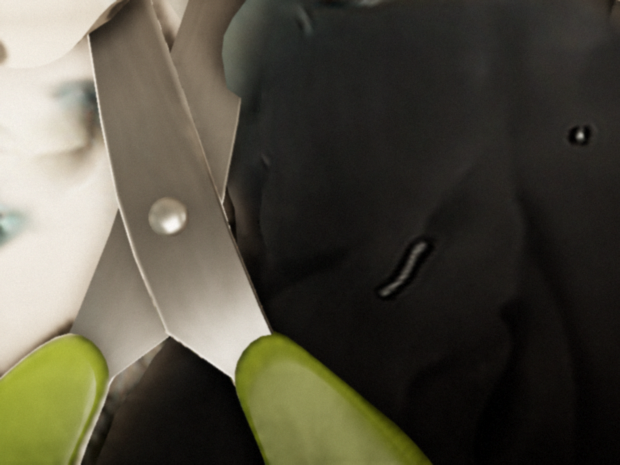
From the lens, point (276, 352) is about 10cm away.
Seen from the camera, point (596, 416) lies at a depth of 10cm.
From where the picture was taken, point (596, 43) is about 10cm away.
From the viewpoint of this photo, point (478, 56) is 10cm away.
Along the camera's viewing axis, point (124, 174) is 10cm out.
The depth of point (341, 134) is 9cm.
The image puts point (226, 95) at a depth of 10cm.
